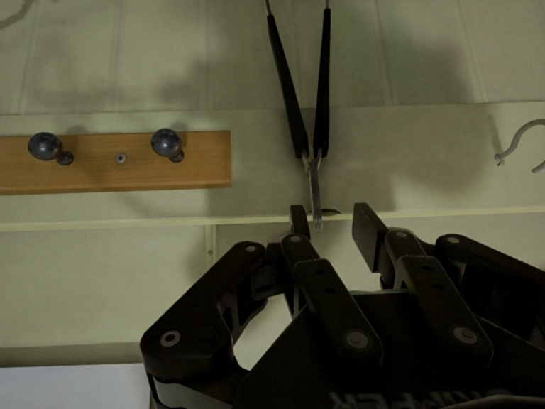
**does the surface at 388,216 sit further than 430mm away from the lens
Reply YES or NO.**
NO

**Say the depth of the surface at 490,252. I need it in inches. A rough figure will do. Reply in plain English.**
The camera is separated from the surface at 490,252 by 4in.

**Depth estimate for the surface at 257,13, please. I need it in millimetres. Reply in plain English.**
The distance between the lens and the surface at 257,13 is 301mm.

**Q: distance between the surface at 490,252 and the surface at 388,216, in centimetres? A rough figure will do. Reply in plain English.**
The distance from the surface at 490,252 to the surface at 388,216 is 14cm.

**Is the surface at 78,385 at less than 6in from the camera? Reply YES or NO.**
NO

